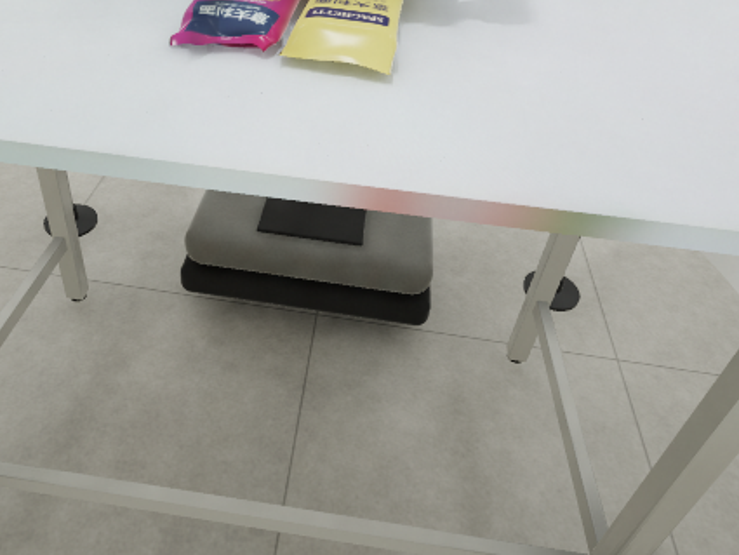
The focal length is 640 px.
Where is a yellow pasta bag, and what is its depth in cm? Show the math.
Pixel: (366, 26)
Edge pixels: (304, 7), (397, 24)
Span in pixels = √((397 - 304)² + (24 - 7)²) = 95 px
Real span ≈ 8.5 cm
Distance from the camera = focal length × real span / span in pixels = 640 × 8.5 / 95 = 57.3 cm
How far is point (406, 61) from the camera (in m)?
0.556
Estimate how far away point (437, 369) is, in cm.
122.1
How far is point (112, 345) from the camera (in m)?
1.221
